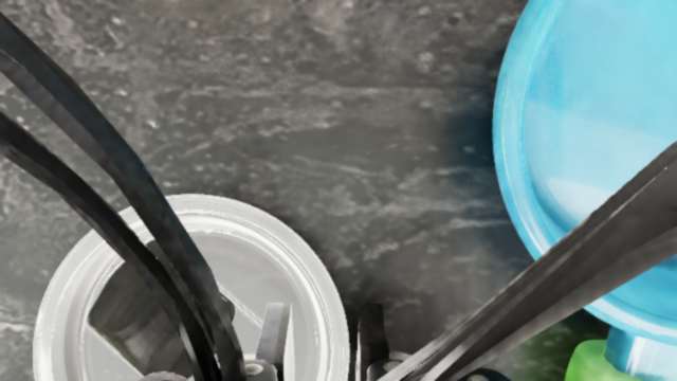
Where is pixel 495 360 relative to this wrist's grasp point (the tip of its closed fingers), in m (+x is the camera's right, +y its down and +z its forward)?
(0.052, 0.009, 0.009)

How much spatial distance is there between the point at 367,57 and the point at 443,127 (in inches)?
1.27

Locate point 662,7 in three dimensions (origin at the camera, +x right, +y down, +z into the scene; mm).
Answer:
(91, -51, 202)

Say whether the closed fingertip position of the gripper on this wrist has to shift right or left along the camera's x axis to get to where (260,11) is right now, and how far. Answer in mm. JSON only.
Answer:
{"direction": "left", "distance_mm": 21}

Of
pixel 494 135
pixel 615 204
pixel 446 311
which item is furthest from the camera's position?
pixel 446 311

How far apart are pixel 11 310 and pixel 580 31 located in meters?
0.190

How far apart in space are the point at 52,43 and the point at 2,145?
5.00 inches

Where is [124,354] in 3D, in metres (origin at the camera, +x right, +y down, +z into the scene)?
(-0.063, 0.048, 0.214)

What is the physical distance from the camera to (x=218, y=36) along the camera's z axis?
22.8 cm

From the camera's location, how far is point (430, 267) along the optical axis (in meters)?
0.225

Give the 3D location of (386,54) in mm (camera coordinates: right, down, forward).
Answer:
(15, -43, 227)

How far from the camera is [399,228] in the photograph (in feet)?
0.739

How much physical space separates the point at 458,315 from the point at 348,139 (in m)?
0.064

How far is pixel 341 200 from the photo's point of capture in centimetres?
22.6

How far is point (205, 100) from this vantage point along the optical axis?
22.7 centimetres

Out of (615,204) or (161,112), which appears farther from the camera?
(161,112)

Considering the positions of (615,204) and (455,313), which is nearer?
(615,204)

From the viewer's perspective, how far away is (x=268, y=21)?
228 mm

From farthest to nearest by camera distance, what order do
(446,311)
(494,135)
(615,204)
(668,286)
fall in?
(446,311) > (668,286) > (494,135) > (615,204)

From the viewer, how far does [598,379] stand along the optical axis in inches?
7.30

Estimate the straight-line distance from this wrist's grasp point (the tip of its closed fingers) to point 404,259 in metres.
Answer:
0.034

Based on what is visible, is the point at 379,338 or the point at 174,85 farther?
the point at 174,85

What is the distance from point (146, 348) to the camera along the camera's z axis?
0.700 ft

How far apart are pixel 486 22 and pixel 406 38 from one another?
0.025 meters

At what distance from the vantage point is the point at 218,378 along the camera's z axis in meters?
0.164
